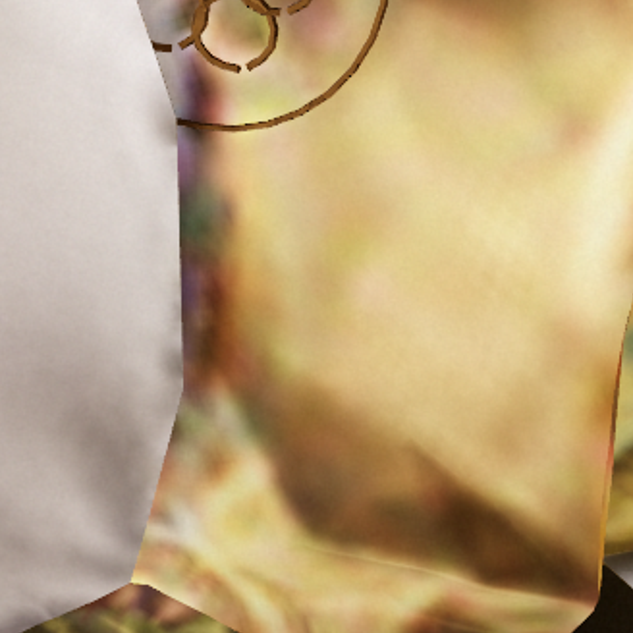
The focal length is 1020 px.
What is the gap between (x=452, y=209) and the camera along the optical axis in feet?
0.296

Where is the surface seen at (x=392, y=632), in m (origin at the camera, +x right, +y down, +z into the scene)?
(0.007, 0.031, 0.111)

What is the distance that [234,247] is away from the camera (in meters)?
0.096

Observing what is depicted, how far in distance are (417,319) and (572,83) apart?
26 millimetres

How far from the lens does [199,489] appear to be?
4.24 inches

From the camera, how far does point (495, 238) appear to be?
0.091m

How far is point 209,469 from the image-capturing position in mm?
106

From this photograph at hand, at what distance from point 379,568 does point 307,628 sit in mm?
14

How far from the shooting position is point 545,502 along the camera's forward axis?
0.102 meters

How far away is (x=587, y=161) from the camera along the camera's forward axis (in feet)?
0.279

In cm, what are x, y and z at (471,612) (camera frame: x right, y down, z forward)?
(1.4, 2.8, 10.7)

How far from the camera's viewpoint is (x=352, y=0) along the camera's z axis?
82 millimetres

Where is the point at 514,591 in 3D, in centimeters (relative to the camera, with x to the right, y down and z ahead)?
(1.8, 2.5, 10.3)

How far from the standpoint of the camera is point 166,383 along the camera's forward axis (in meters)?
0.096

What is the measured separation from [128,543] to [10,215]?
0.036 meters
